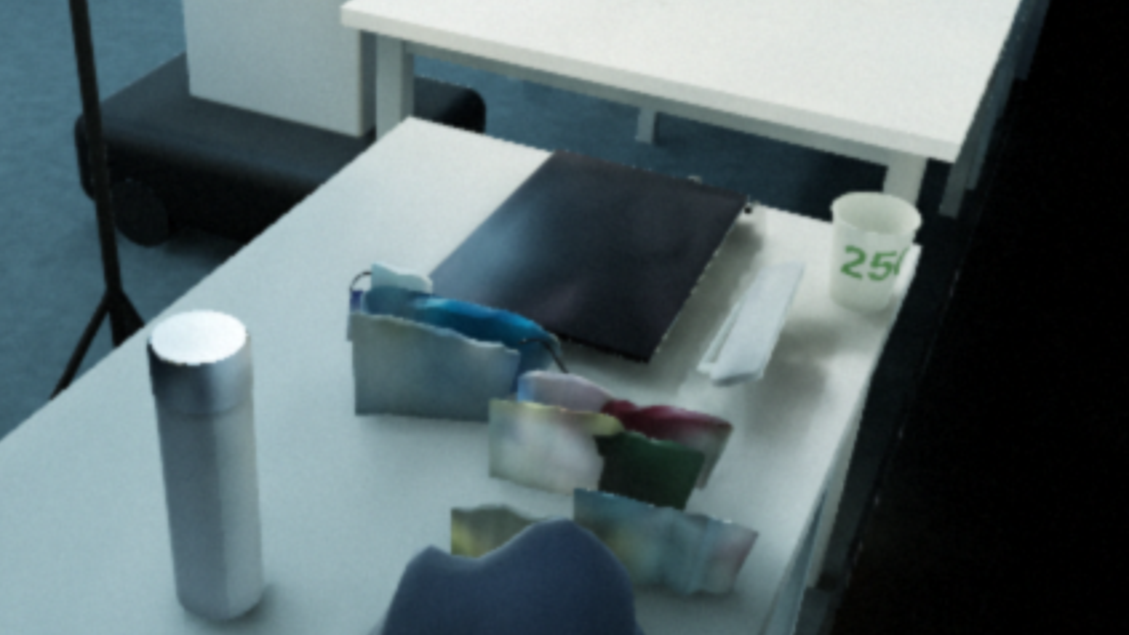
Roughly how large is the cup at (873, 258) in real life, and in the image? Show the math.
True size ≈ 11.4 cm
Edges: (869, 312), (878, 194)
Size in the image = sqrt((878 - 869)^2 + (312 - 194)^2) = 118 px
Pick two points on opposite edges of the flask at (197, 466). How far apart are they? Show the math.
True size ≈ 5.9 cm
Edges: (163, 470), (256, 460)
Size in the image = sqrt((256 - 163)^2 + (470 - 460)^2) = 94 px
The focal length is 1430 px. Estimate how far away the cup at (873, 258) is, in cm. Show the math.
Distance = focal length * true size / size in the image = 1430 * 11.4 / 118 = 138.2 cm
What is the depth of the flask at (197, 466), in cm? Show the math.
Distance = focal length * true size / size in the image = 1430 * 5.9 / 94 = 89.8 cm
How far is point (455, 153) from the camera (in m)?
1.593
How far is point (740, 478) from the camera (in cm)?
116.2
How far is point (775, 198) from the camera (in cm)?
310.9
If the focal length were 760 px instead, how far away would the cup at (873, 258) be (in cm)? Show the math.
Distance = focal length * true size / size in the image = 760 * 11.4 / 118 = 73.4 cm
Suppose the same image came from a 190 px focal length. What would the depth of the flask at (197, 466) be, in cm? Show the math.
Distance = focal length * true size / size in the image = 190 * 5.9 / 94 = 11.9 cm
